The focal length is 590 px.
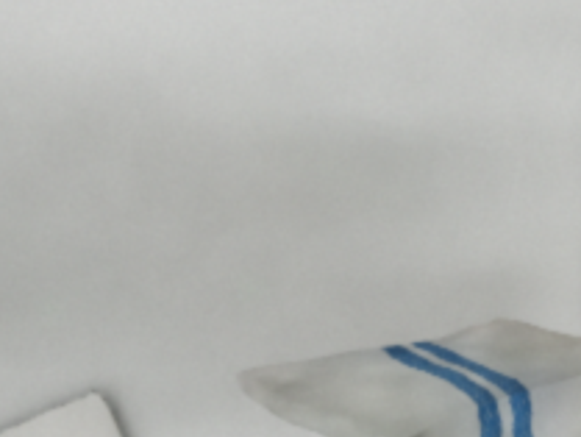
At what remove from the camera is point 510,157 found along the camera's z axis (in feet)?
1.29

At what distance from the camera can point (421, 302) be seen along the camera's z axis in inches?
15.71

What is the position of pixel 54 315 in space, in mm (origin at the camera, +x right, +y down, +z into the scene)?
(-131, 60, 372)

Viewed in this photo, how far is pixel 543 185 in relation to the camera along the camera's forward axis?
1.310 ft

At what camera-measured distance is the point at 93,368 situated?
0.38 meters

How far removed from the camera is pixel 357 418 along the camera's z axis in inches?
7.40

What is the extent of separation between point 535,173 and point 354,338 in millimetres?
174

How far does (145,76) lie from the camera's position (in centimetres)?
36.1

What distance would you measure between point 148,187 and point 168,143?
0.093 feet

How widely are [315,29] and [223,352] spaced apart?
20.9 centimetres

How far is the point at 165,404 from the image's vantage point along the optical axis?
386mm

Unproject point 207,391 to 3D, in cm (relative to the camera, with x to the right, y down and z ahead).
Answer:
(-4.8, 11.4, 38.9)

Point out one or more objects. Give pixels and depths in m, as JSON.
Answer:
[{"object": "folded cloths", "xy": [512, 399], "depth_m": 0.187}]

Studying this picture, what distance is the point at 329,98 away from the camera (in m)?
0.37
